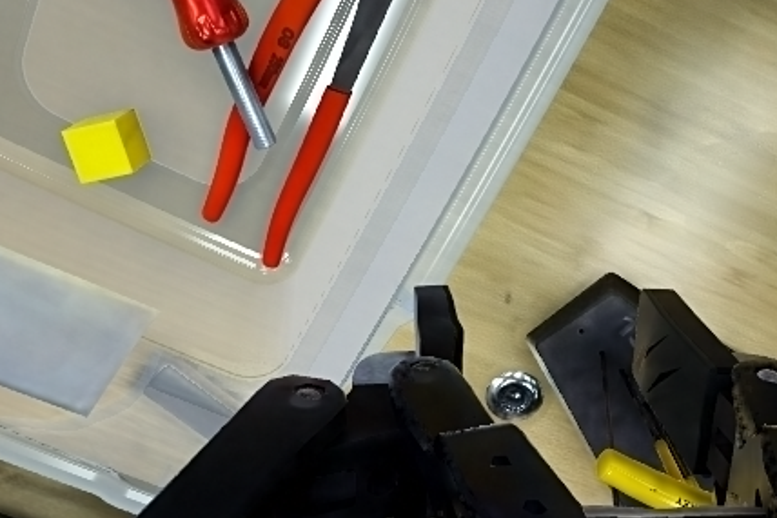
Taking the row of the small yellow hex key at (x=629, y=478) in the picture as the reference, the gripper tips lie above it.
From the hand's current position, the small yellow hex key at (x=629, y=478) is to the right.
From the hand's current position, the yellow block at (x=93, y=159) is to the left.
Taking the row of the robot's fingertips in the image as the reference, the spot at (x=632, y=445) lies below it.
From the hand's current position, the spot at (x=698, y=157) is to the right.
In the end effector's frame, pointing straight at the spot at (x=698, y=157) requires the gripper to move down.
